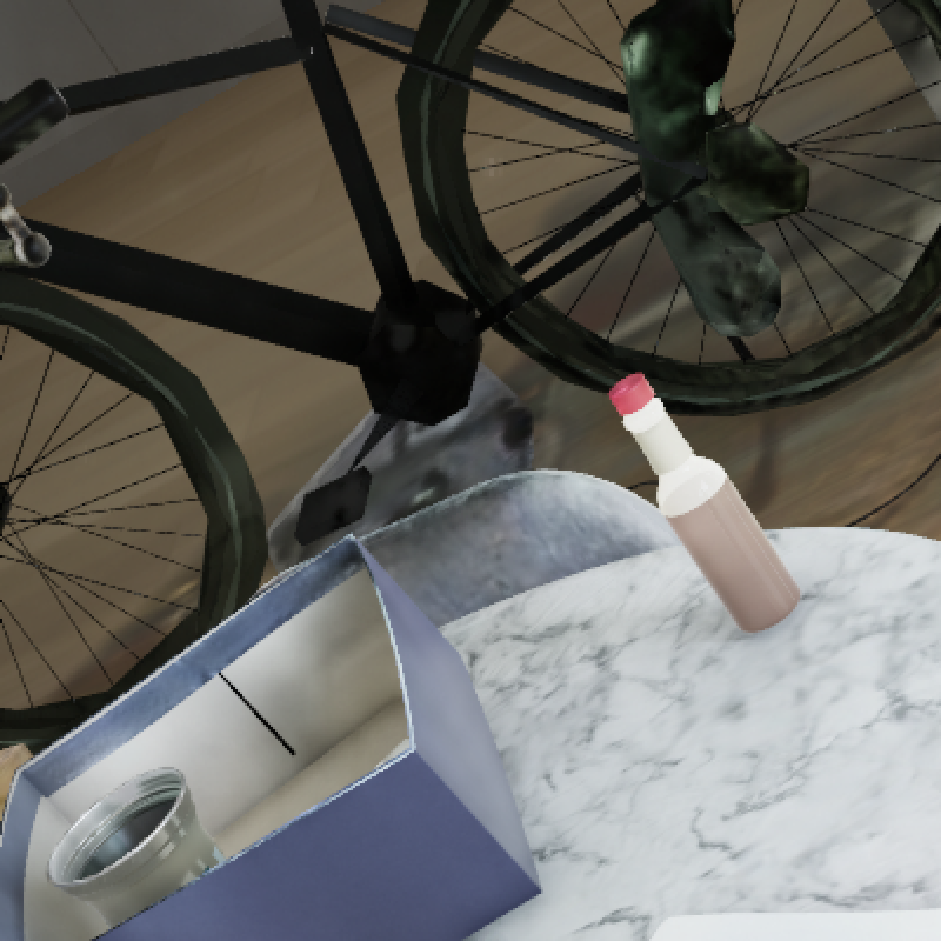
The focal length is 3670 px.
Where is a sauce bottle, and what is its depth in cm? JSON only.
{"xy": [725, 521], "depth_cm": 217.2}
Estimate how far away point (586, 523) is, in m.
2.45
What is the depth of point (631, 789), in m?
2.13
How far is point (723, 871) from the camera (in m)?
1.99
